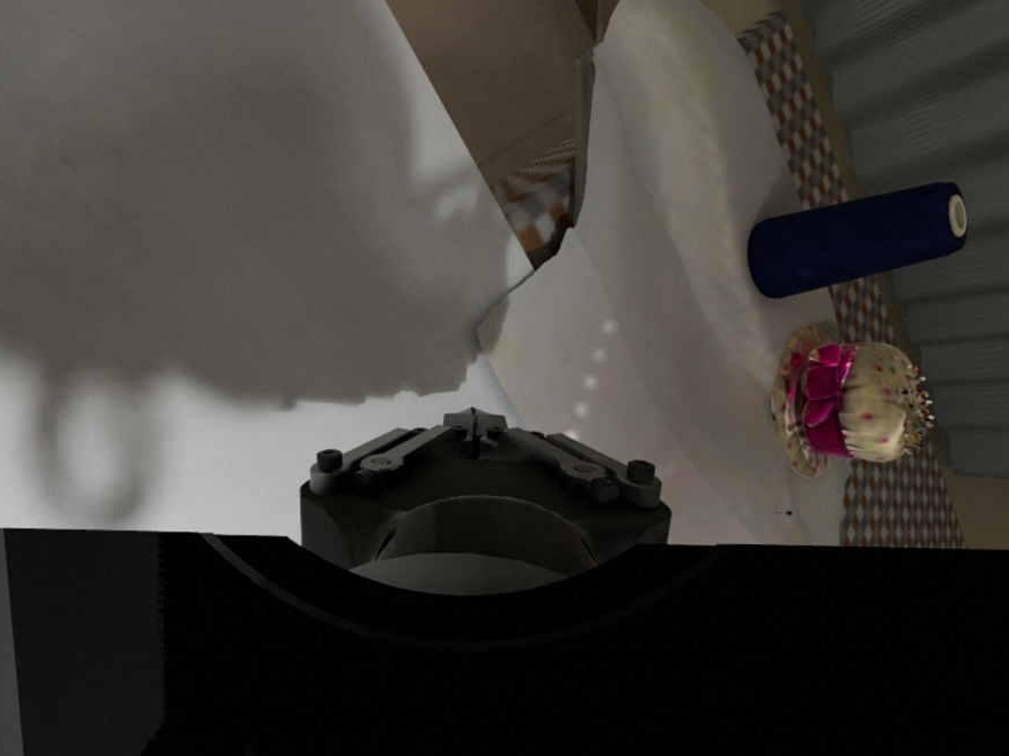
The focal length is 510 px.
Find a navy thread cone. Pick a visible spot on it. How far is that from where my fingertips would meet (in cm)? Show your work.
Where the fingertips would meet: pixel (472, 412), depth ≈ 24.3 cm
Navy thread cone: pixel (791, 239), depth ≈ 34.7 cm
Ahead = object depth - fingertip depth = 34.7 - 24.3 = 10.4 cm
Right of the fingertips ≈ 22.6 cm
Down from the fingertips ≈ -11.2 cm
Distance = sqrt(ahead^2 + right^2 + down^2) = sqrt(10.4^2 + 22.6^2 + (-11.2)^2) = 27.3 cm
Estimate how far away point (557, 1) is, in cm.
142.5
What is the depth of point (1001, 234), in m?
1.127
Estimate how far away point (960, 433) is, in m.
1.435
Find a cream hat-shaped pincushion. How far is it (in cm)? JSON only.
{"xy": [810, 395], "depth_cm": 36.5}
